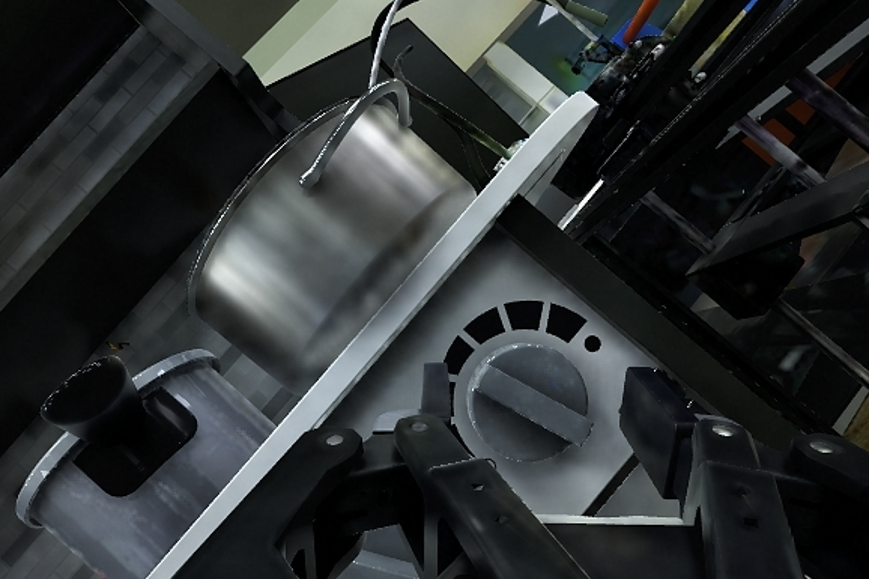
Straight-line range from the fingertips to the spot at pixel (12, 405): 43.9cm.
Along the gripper's pointing direction, the silver metal pan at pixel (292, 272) lies ahead of the fingertips by 1.2cm.
For a straight-on approach to the spot at pixel (445, 205), shift the end effector 2.8cm left and 5.3cm up.
In the pointing direction, the distance still to close between the jaws and the spot at pixel (445, 205) is 3.3cm.
The along-axis distance from the fingertips to the spot at pixel (317, 300) works out to 1.0cm.
Before approaching the silver metal pan, the arm must first move 7.7cm left and 3.4cm up.
